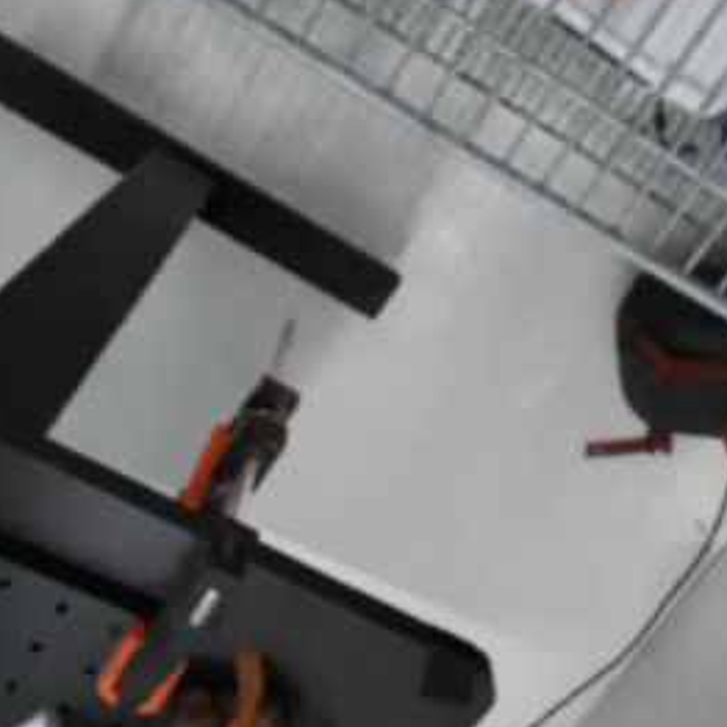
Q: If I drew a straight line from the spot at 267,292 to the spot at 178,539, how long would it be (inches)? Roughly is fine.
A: Approximately 31 inches.
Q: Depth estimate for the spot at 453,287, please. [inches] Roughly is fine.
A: Approximately 45 inches.
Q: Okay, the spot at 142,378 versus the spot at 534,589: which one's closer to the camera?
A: The spot at 142,378.
